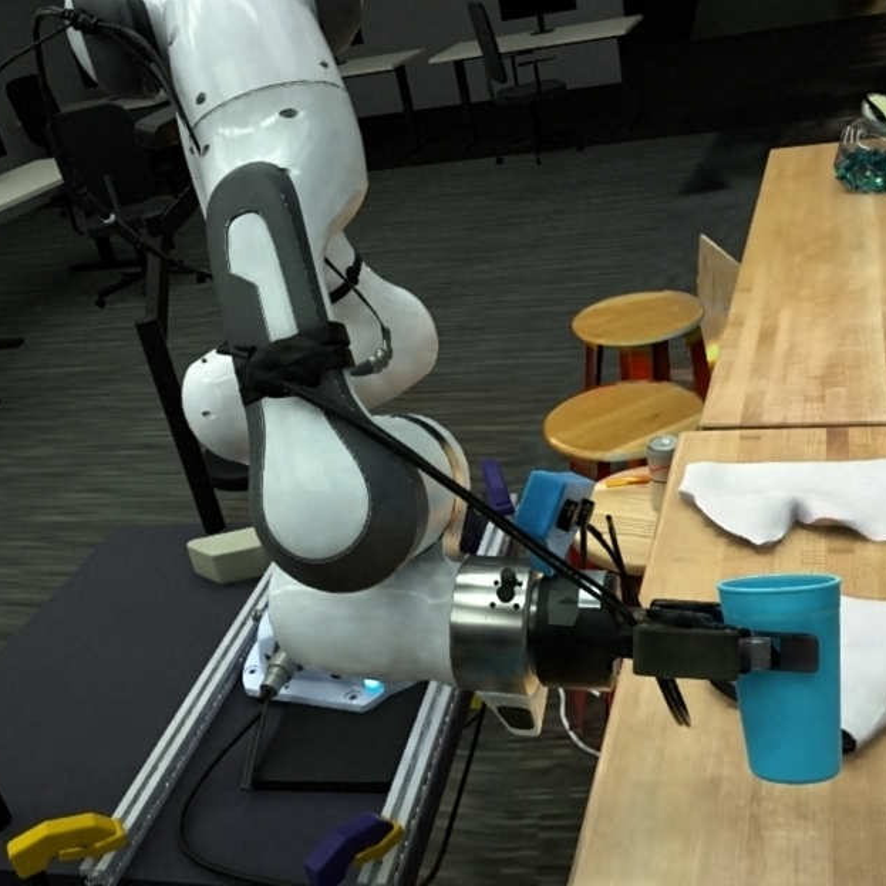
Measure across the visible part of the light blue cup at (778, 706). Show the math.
True size ≈ 13.0 cm
Edges: (778, 574), (778, 783)
Size in the image = 783 − 574 = 209 px
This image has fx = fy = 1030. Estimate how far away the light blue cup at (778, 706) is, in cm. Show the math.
Depth = focal length × true size ÷ size in the image = 1030 × 13.0 ÷ 209 = 64.1 cm
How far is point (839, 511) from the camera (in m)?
1.08
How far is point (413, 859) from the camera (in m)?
0.88
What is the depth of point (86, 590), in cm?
134.6
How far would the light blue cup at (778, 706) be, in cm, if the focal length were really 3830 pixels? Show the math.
Depth = focal length × true size ÷ size in the image = 3830 × 13.0 ÷ 209 = 238.2 cm
